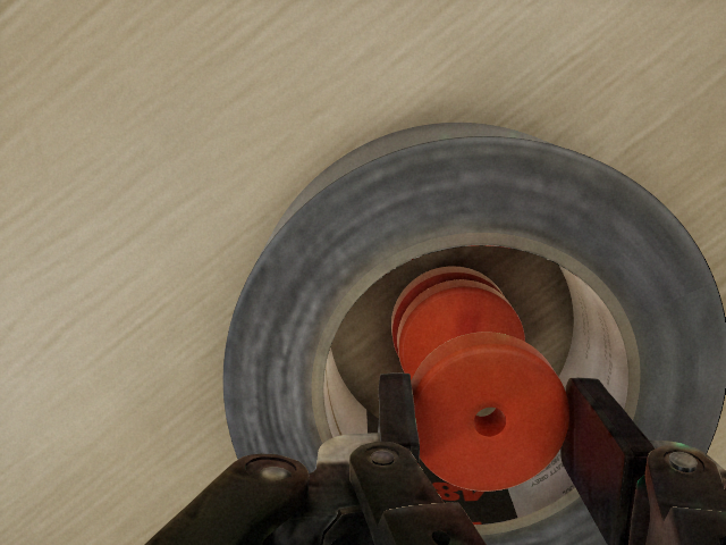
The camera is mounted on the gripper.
<question>What's the as-the-crow-flies distance from the red-orange disc at (512, 380) to the point at (626, 242), in centimetres?</question>
<answer>approximately 4.4 centimeters</answer>
<question>What's the as-the-crow-flies distance from the point at (137, 239) to the point at (235, 69), in centimetres?</question>
<answer>approximately 5.9 centimeters</answer>
<question>What's the as-the-crow-flies distance from the point at (412, 103) to the point at (687, 72), in centimetres?</question>
<answer>approximately 8.0 centimeters</answer>
